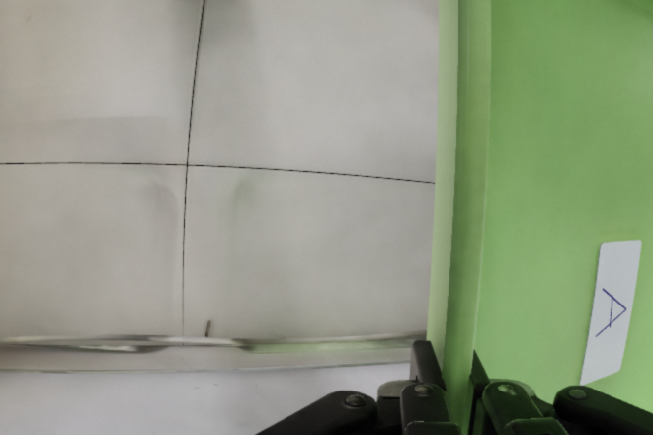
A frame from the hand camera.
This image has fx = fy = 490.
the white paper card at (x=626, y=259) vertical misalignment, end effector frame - up: 2.5 centimetres
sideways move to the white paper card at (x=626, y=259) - right: 10.6 centimetres
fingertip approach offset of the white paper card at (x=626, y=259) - 6.6 centimetres
